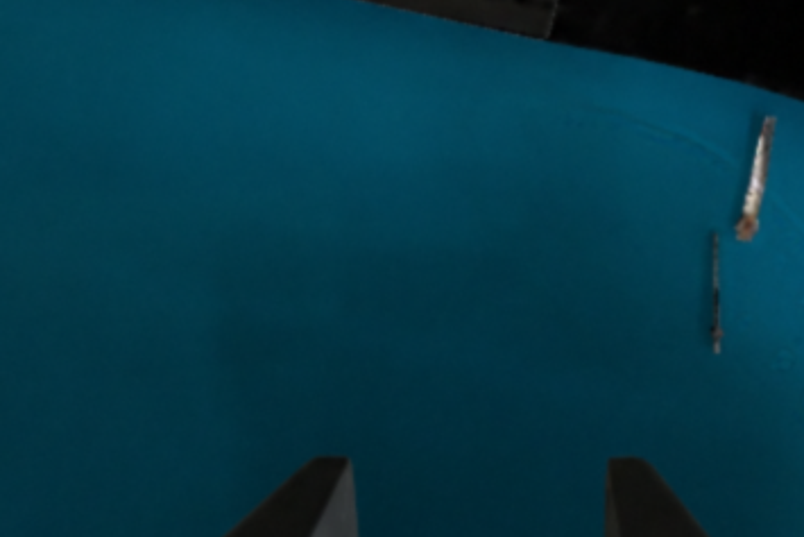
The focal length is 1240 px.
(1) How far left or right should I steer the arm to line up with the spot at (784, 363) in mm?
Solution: right: 32 mm
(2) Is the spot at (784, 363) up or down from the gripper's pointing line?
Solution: down
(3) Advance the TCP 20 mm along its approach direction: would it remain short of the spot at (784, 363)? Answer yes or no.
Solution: yes
